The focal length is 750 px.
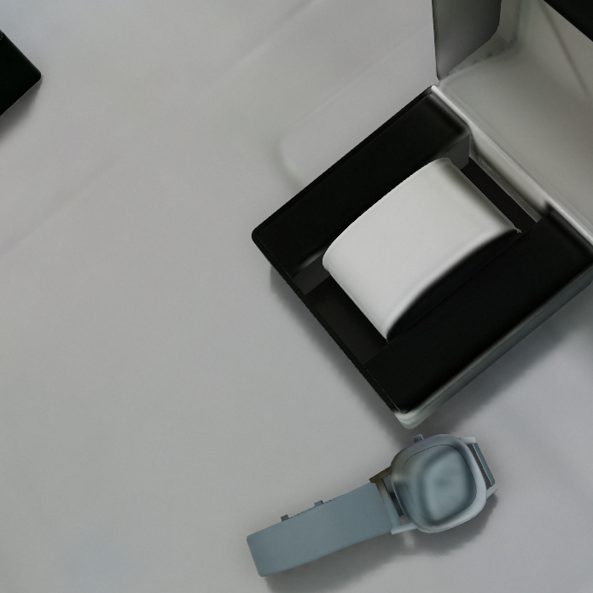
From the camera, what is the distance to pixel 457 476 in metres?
0.29

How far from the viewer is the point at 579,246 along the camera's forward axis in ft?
0.94

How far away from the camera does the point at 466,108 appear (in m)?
0.31

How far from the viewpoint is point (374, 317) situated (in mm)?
299

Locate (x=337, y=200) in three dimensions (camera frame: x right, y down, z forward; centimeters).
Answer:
(1.7, -4.0, 31.4)

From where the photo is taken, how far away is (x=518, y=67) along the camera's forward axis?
30.9cm

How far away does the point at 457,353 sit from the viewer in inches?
11.31

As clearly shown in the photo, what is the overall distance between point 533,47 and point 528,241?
7.9cm

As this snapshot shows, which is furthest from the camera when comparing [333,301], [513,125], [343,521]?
[333,301]

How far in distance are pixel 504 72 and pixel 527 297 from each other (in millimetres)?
96

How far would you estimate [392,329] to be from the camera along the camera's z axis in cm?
29.4

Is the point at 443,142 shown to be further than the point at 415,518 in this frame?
Yes

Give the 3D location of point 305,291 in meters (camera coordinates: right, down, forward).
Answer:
(0.004, -0.002, 0.333)

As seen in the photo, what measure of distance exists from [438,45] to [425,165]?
4.8 cm

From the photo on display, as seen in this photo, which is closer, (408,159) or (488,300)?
(488,300)

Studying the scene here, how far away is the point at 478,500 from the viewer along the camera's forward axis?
0.29 metres

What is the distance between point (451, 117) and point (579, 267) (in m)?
0.08

